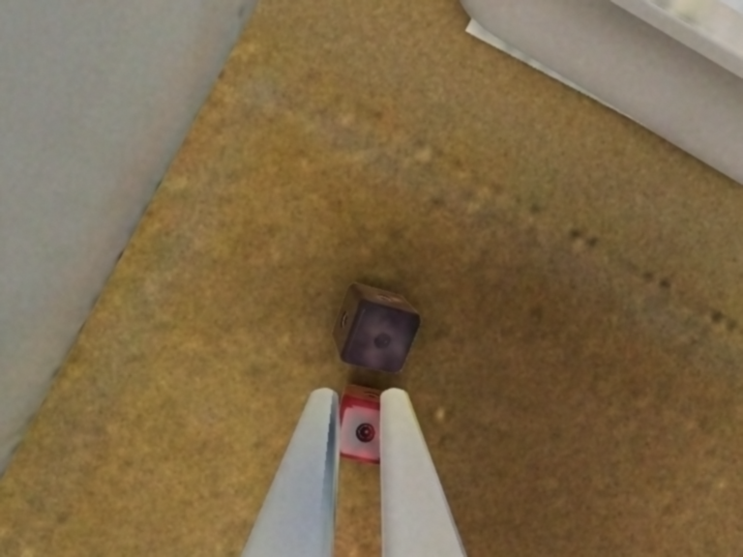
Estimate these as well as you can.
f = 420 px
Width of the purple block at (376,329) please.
around 4.6 centimeters
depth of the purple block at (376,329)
around 21.5 centimeters
